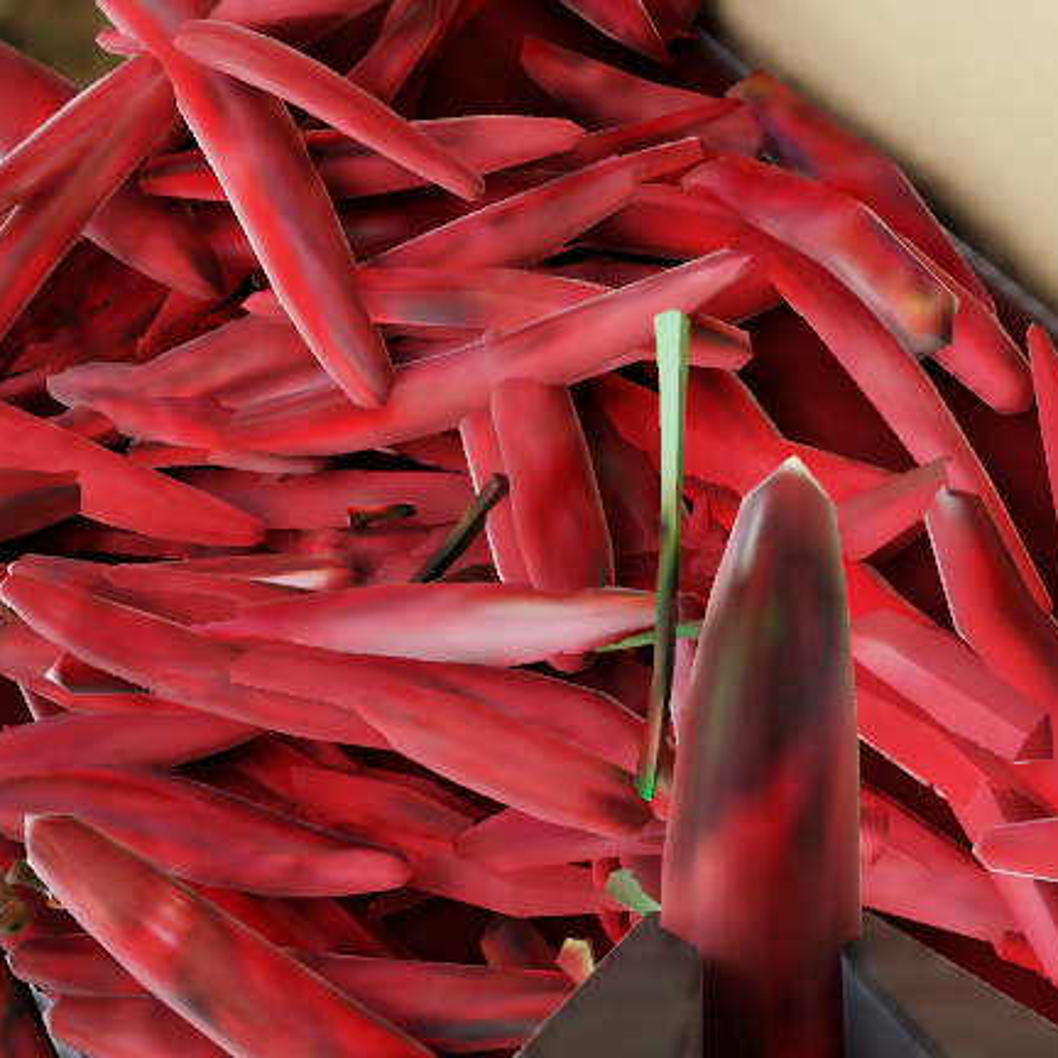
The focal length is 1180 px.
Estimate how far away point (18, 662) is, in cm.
24.6
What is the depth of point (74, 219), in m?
0.230
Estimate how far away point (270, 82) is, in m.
0.212
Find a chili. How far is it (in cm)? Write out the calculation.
Position in the image: (770, 694)
Edges: (675, 755), (859, 755)
Span in pixels = 859 - 675 = 184 px
True span ~ 1.5 cm
Depth = focal length * true span / span in pixels = 1180 * 1.5 / 184 = 9.6 cm
